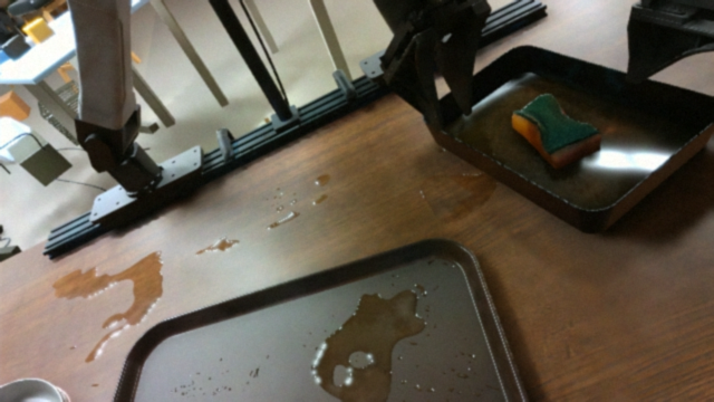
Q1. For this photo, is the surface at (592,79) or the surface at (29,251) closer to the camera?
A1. The surface at (592,79)

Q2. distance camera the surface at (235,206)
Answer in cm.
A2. About 66.8 cm

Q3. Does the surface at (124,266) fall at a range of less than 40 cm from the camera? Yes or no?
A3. No

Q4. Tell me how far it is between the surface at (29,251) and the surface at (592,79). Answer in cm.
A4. About 92.2 cm

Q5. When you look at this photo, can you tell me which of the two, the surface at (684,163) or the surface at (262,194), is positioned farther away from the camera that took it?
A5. The surface at (262,194)

